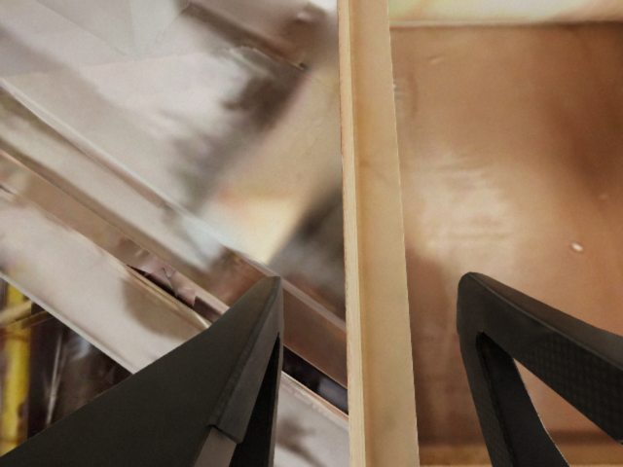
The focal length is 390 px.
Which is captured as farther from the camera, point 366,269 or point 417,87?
point 417,87

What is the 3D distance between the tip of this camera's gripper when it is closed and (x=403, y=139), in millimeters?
84

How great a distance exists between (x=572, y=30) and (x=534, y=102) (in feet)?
0.140

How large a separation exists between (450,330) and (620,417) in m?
0.093

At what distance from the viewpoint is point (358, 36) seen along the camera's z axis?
0.126 m

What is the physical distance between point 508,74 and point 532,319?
13.9cm

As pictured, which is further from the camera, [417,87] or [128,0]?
[417,87]

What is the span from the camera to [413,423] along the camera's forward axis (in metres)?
0.097

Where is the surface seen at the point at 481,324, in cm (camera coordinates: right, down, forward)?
(3.7, 2.0, 8.6)

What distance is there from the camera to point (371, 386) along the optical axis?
9.9cm

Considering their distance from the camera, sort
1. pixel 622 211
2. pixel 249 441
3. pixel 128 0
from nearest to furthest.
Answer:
pixel 249 441
pixel 128 0
pixel 622 211

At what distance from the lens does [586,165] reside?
0.516ft

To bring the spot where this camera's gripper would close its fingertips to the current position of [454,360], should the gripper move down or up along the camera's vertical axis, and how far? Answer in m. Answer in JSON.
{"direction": "down", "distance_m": 0.030}

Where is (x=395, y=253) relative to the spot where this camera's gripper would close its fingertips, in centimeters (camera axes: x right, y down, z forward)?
(0.8, -1.0, 0.8)

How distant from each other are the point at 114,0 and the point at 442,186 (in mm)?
137

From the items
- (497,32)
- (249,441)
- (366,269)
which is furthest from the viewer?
(497,32)

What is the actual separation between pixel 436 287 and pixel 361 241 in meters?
0.051

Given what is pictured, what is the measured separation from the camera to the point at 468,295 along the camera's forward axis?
93mm

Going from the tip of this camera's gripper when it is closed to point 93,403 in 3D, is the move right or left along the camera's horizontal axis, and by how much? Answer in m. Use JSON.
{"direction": "left", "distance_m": 0.039}

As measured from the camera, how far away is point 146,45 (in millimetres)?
170

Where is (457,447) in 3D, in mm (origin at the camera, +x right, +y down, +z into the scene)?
(49, 72, 131)

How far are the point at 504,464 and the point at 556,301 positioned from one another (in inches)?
3.41

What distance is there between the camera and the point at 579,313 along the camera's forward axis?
14.2cm

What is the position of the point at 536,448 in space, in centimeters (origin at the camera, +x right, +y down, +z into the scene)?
(4.4, 4.2, 7.6)

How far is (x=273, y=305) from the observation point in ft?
0.248

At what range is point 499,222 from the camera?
0.495ft

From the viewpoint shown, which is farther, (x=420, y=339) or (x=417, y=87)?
(x=417, y=87)
